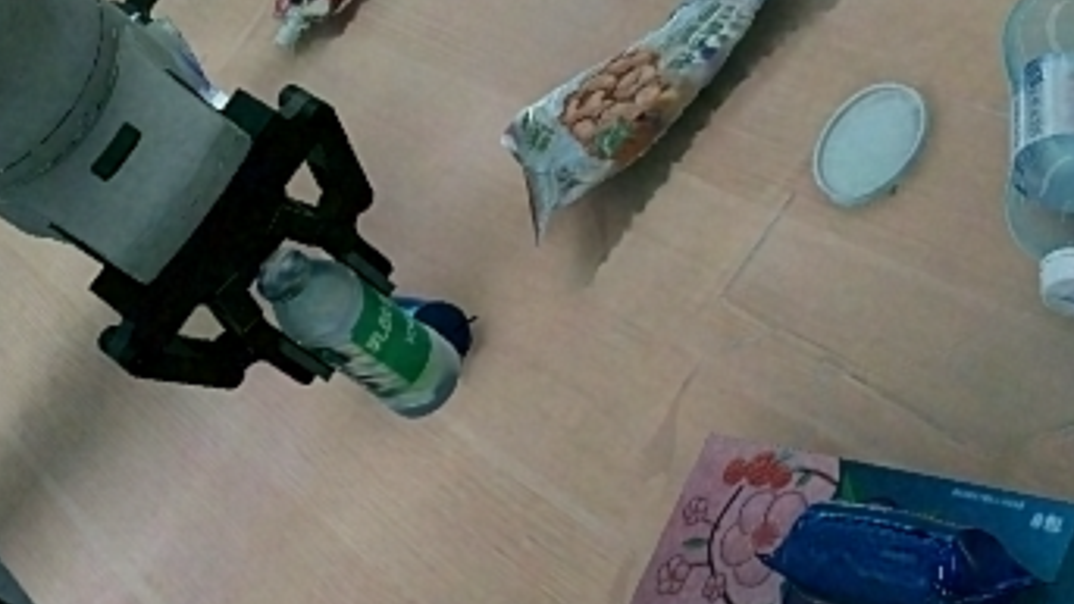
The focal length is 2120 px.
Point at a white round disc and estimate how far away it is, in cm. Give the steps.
Position in the image: (862, 136)
Edges: (823, 190), (920, 94)
Span in pixels = √((920 − 823)² + (190 − 94)²) = 136 px
Actual span ≈ 7.1 cm
Depth = focal length × actual span / span in pixels = 2120 × 7.1 / 136 = 110.7 cm
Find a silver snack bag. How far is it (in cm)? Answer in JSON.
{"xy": [684, 54], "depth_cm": 120.0}
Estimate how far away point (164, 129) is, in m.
0.738
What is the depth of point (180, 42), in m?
1.183
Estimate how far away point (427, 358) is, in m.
0.938
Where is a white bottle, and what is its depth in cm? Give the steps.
Position in the image: (421, 358)
Edges: (330, 365), (381, 296)
Span in pixels = √((381 − 330)² + (365 − 296)²) = 86 px
Actual span ≈ 3.7 cm
Depth = focal length × actual span / span in pixels = 2120 × 3.7 / 86 = 91.2 cm
